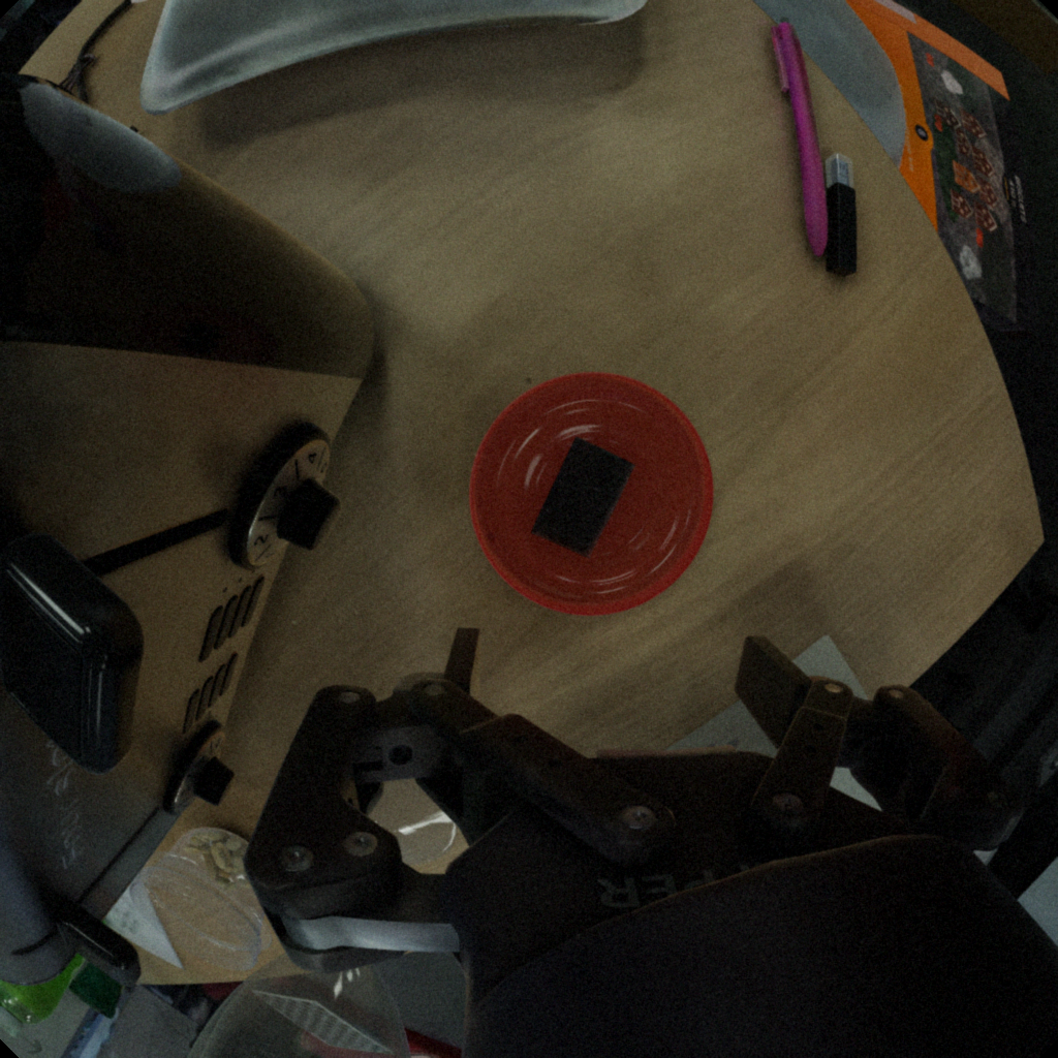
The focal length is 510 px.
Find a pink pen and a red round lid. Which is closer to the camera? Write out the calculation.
Pink pen: at (809, 133), depth ≈ 14.9 cm
Red round lid: at (578, 471), depth ≈ 18.2 cm
Depths: 14.9 < 18.2
Closer: pink pen
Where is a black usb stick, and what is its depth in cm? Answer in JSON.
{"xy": [845, 243], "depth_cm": 16.0}
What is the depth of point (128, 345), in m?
0.06
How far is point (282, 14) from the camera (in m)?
0.10
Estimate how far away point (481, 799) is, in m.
0.09
